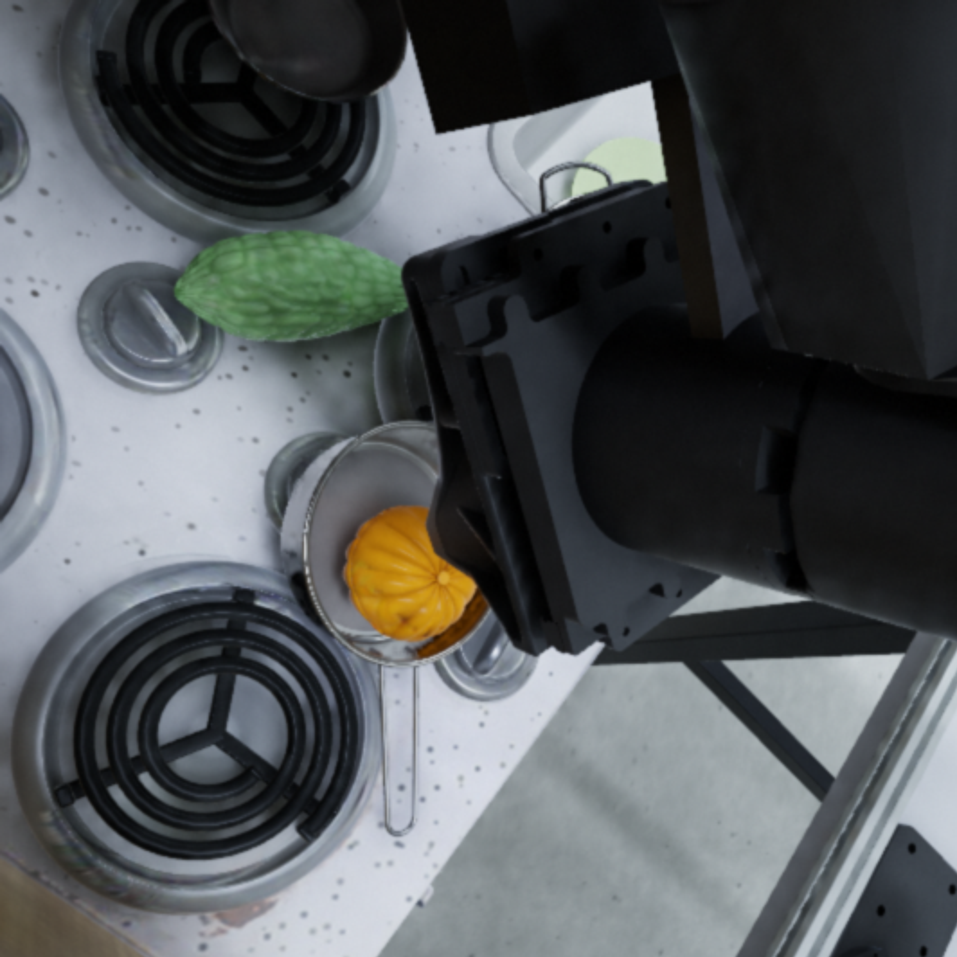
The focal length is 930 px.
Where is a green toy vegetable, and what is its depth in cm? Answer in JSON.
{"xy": [225, 295], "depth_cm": 34.1}
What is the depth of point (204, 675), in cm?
33.9
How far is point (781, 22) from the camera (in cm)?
9.4
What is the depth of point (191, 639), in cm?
33.7
